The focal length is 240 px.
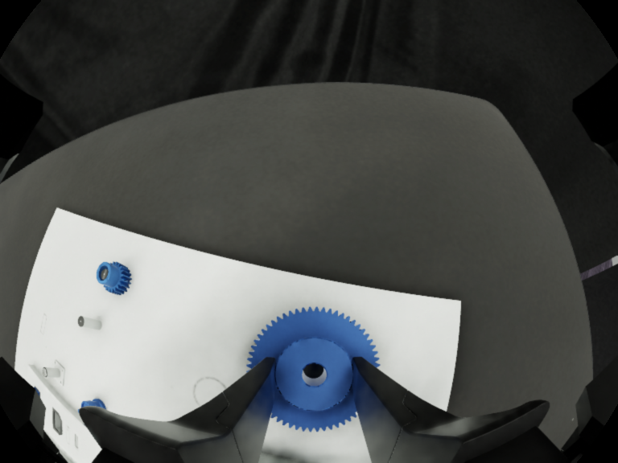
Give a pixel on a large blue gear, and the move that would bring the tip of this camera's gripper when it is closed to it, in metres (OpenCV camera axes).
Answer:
(307, 394), offset (-0.001, 0.008, -0.010)

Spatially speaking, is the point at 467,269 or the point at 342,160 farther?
the point at 342,160

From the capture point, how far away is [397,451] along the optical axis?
0.043 metres

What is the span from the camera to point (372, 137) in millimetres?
200

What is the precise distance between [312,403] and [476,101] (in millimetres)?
366

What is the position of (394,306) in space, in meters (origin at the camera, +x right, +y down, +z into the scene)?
(0.050, 0.044, 0.133)

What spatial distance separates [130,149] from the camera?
202mm

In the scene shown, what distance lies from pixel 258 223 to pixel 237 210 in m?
0.019

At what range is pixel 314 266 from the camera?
0.152 meters

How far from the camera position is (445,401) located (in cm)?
10.6

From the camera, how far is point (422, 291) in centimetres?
14.4

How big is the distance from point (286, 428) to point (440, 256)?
0.148 meters

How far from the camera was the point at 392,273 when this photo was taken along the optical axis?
149 millimetres

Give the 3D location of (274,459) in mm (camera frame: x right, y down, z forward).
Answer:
(-19, 125, 91)

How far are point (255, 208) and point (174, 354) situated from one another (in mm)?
112

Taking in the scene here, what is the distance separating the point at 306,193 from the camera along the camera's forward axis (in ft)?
0.572

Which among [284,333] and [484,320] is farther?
[484,320]

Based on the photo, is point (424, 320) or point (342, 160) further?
point (342, 160)
